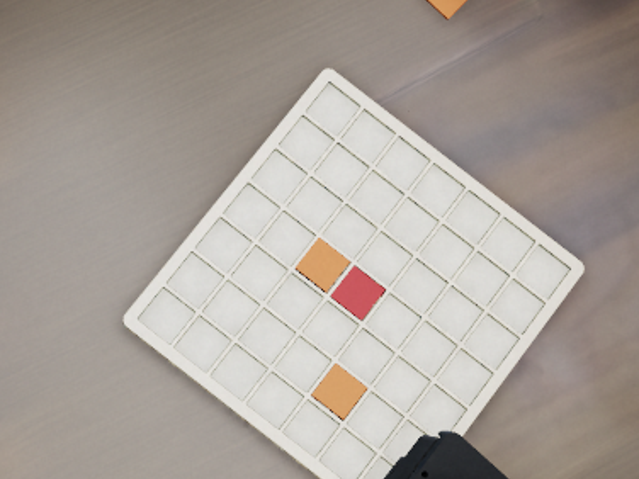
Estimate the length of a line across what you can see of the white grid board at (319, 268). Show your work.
True size ≈ 21.7 cm
Opposite edges: (222, 192), (488, 400)
Size in the image = √((488 − 222)² + (400 − 192)²) = 338 px
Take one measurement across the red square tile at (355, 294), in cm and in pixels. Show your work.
True size ≈ 2.7 cm
Opposite edges: (345, 309), (370, 276)
Size in the image = √((370 − 345)² + (309 − 276)²) = 41 px
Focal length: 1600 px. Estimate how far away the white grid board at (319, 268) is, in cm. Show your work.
Depth = focal length × true size / size in the image = 1600 × 21.7 / 338 = 102.7 cm
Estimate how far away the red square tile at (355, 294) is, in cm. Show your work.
Depth = focal length × true size / size in the image = 1600 × 2.7 / 41 = 105.4 cm
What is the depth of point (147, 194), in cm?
103.3
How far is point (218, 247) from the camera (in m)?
1.027
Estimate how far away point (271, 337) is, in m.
1.020
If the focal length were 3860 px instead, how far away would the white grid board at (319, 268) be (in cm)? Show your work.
Depth = focal length × true size / size in the image = 3860 × 21.7 / 338 = 247.8 cm
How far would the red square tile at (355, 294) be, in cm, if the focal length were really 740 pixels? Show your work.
Depth = focal length × true size / size in the image = 740 × 2.7 / 41 = 48.7 cm
